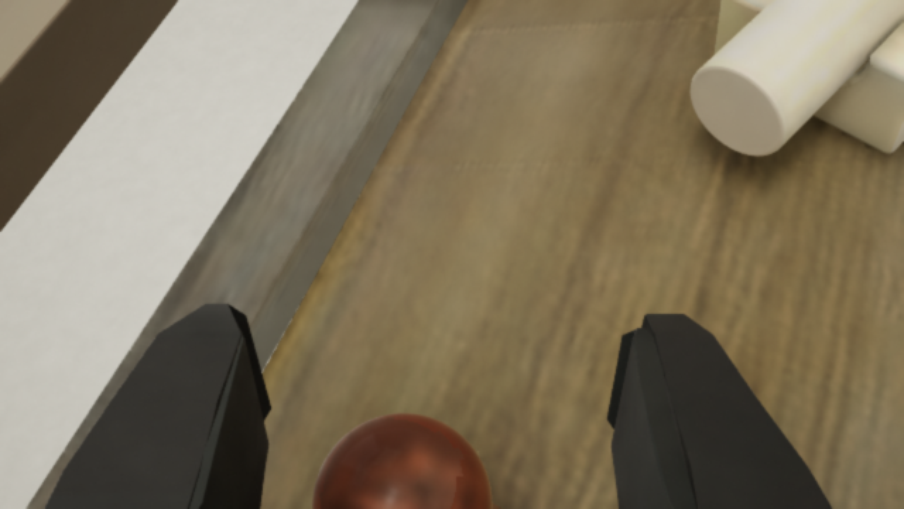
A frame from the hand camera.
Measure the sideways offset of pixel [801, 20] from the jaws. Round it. right 9 centimeters
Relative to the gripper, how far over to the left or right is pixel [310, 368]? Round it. left 4 centimeters
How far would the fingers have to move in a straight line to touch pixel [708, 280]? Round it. ~13 centimeters
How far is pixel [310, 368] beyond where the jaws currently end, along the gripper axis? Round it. ~8 centimeters
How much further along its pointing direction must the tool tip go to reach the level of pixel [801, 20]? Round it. ~12 centimeters
